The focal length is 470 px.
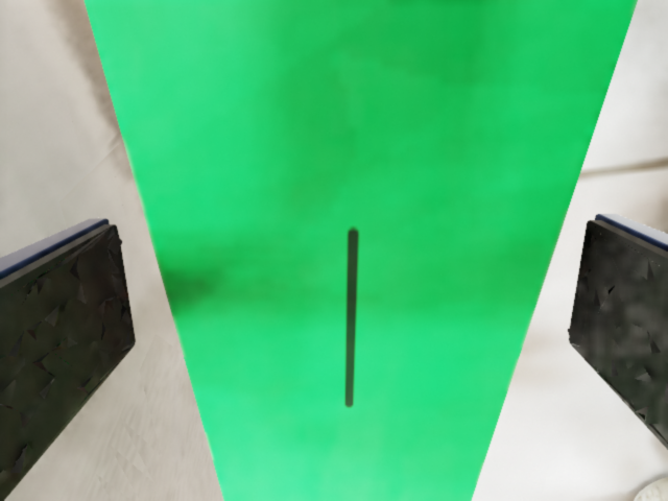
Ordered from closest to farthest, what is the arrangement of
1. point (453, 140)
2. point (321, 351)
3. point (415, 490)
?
point (453, 140)
point (321, 351)
point (415, 490)

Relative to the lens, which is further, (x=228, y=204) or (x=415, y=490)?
(x=415, y=490)

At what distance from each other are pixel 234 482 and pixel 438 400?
5.5cm

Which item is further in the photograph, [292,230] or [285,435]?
[285,435]

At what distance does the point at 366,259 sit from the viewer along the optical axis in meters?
0.073

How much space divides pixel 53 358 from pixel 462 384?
0.069 meters

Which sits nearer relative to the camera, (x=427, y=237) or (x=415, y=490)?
(x=427, y=237)

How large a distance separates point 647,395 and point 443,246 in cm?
3.7

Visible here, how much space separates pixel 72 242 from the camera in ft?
0.251

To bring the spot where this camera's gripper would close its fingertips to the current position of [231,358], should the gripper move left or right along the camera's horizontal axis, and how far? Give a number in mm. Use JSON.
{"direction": "left", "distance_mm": 22}

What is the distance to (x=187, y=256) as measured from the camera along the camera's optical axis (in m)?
0.073

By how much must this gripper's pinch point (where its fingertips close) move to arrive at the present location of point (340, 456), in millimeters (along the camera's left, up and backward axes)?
(2, -39, -14)

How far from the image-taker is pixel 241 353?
0.085 m

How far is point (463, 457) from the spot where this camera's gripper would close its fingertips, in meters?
0.049

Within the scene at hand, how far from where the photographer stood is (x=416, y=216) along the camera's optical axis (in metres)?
0.068

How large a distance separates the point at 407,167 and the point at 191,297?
0.135 ft

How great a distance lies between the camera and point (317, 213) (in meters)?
0.068

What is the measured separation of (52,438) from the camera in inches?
2.67

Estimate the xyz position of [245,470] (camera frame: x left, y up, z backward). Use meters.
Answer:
(0.020, -0.051, -0.109)

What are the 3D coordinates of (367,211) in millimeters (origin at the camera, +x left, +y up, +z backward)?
(-5, 6, -68)

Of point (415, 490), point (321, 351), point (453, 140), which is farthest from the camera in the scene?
point (415, 490)

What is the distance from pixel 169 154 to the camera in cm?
6.3

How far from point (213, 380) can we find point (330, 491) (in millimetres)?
46

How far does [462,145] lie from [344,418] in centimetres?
6.1

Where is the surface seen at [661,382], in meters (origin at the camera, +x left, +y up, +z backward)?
(-0.046, -0.018, -0.066)

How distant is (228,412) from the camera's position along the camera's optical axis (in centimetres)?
9.6

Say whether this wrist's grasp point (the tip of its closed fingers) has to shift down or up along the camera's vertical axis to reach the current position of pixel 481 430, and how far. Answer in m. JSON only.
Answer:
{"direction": "down", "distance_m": 0.031}
